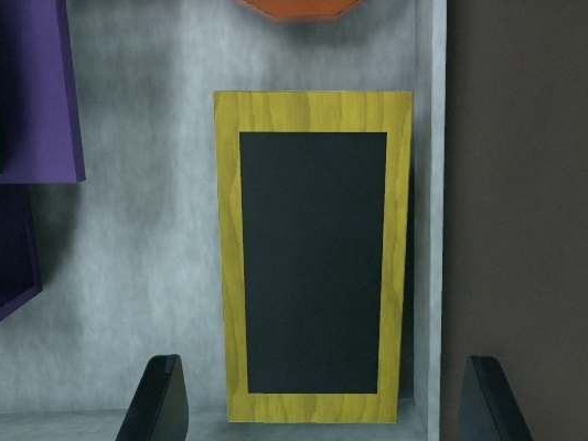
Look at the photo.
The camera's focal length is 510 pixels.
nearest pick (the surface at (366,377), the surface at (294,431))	The surface at (366,377).
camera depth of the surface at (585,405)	16 cm.
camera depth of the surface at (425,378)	13 cm.
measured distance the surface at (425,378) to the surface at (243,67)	9 cm.
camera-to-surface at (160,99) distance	13 cm.
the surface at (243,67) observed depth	13 cm.
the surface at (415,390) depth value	15 cm.
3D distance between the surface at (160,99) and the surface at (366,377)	9 cm.
